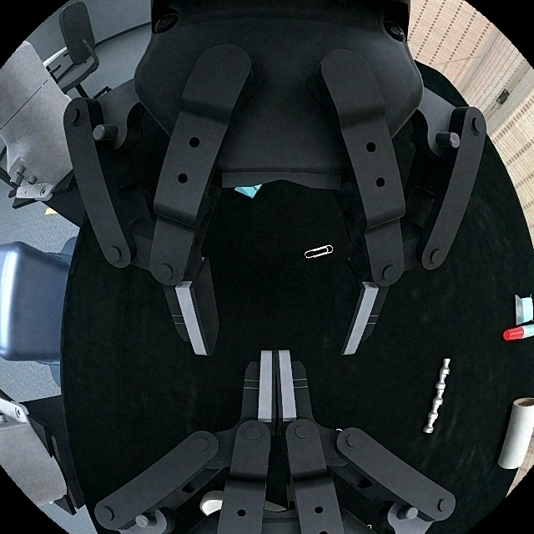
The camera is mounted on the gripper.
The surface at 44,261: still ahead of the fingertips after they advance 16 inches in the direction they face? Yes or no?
No.
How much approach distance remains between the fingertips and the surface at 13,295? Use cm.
~8.7 centimetres.
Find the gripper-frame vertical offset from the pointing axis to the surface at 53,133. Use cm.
16.8 centimetres up.
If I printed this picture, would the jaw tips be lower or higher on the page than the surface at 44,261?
Lower.
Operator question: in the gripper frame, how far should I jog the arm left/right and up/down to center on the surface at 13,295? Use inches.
16.1 inches left; 1.7 inches down.
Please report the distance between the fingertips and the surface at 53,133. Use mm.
~386 millimetres.
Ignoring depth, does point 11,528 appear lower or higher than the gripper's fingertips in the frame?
Lower.
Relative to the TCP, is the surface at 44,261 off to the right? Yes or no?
No.
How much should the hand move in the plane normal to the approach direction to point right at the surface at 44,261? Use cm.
40.9 centimetres left; 3.2 centimetres down.
